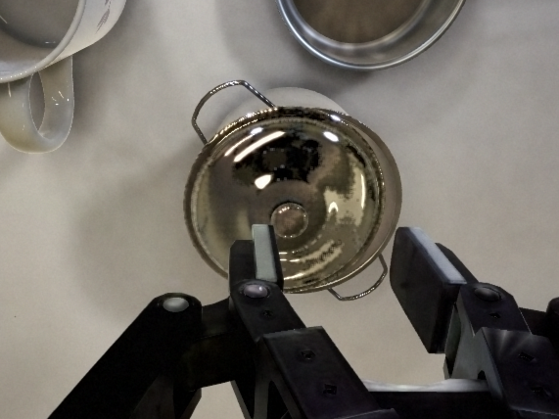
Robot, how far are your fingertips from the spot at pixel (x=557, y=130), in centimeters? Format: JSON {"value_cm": 22.3}
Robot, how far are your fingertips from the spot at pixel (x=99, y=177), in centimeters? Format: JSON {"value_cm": 18.4}
